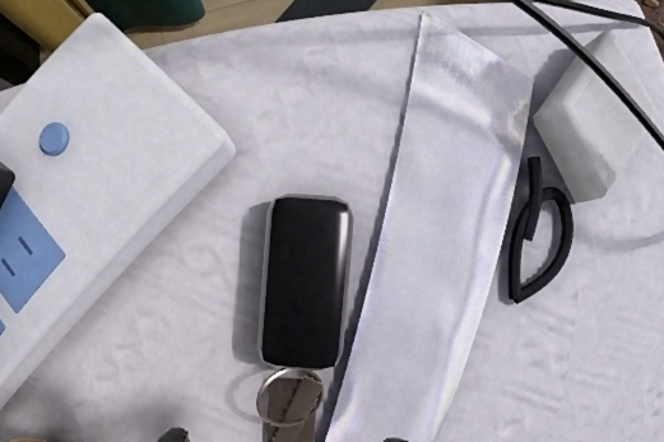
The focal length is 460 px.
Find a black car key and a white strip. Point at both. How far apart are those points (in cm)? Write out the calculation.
Black car key: pixel (303, 221), depth ≈ 15.1 cm
White strip: pixel (422, 344), depth ≈ 15.9 cm
Difference in the image plane ≈ 6.3 cm
Depth difference = 15.9 − 15.1 = 0.8 cm
Straight-line distance = √(difference in the image plane² + depth difference²) = √(6.3² + 0.8²) = 6.4 cm
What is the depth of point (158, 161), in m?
0.143
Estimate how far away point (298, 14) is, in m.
0.921
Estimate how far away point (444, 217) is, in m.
0.161
